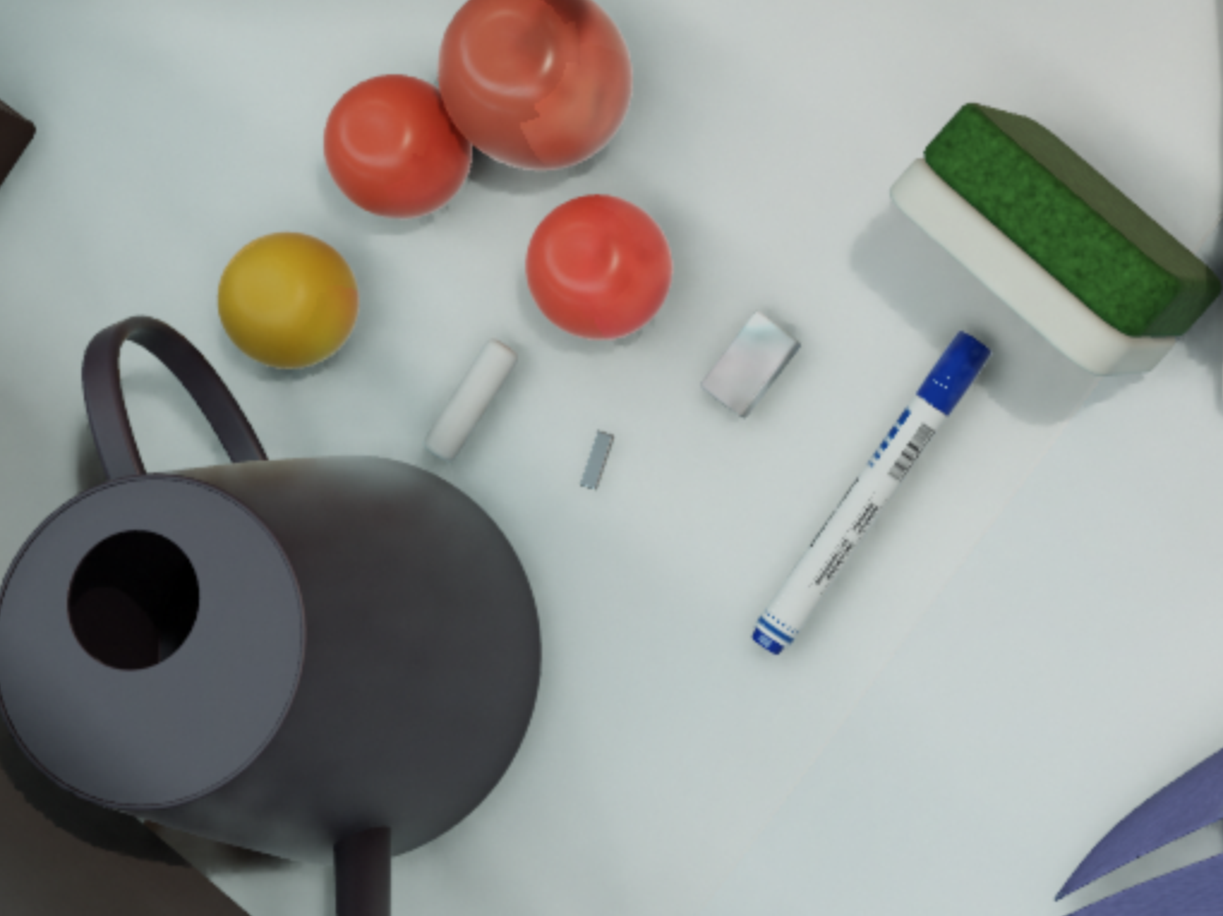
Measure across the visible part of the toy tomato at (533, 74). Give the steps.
True span ≈ 7.1 cm
Edge pixels: (437, 74), (633, 74)
Span in pixels = 633 − 437 = 196 px
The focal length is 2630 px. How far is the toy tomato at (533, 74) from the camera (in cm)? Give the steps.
Distance = focal length × true span / span in pixels = 2630 × 7.1 / 196 = 95.3 cm
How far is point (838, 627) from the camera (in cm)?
97.0
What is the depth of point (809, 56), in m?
1.000
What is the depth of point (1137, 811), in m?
0.937
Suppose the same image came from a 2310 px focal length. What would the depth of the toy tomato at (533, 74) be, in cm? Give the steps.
Distance = focal length × true span / span in pixels = 2310 × 7.1 / 196 = 83.7 cm
